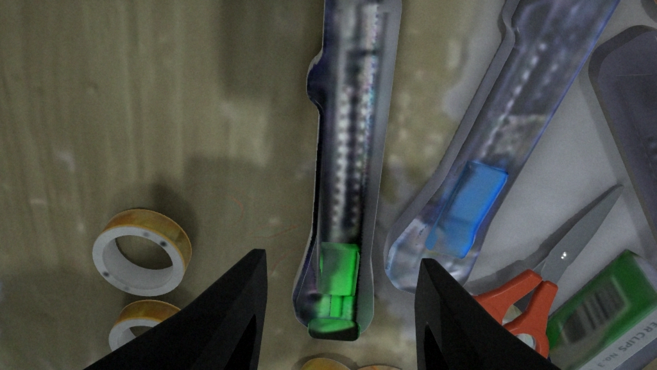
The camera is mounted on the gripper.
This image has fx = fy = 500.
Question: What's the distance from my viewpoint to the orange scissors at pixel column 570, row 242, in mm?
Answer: Estimated at 185 mm.

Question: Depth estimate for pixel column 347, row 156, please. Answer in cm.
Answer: About 16.6 cm.

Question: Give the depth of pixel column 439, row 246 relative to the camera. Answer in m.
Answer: The depth is 0.176 m.

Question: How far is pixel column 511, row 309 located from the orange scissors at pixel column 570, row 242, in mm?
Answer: About 40 mm, straight-line.

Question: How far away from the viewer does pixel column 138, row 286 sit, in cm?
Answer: I'd estimate 20.2 cm.

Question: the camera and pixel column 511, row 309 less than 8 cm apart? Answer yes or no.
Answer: No

